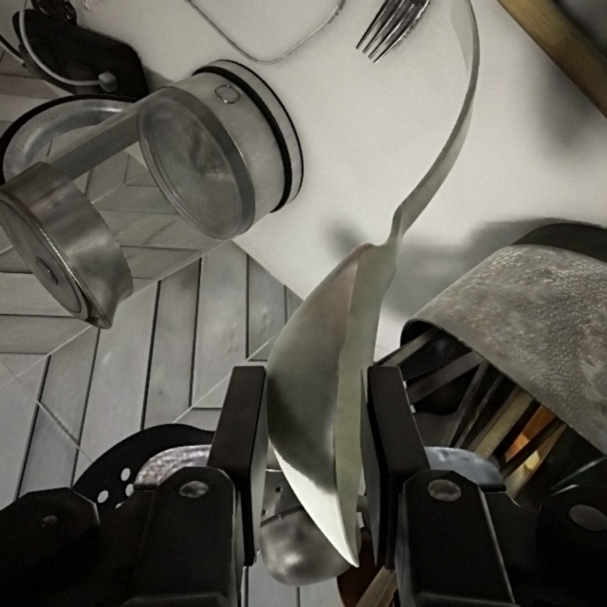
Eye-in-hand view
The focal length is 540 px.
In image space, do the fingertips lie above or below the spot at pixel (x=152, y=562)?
above
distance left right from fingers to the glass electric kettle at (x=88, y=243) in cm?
left: 16.1
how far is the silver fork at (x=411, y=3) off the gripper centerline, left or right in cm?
right: 6.7
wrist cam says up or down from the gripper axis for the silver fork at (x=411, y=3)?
up
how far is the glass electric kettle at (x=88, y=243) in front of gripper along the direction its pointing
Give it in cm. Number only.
28.2
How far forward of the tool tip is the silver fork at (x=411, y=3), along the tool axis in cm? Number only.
28.5
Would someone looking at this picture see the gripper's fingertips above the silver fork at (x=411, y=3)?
no
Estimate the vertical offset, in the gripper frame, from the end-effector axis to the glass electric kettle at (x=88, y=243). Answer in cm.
down: 4.2
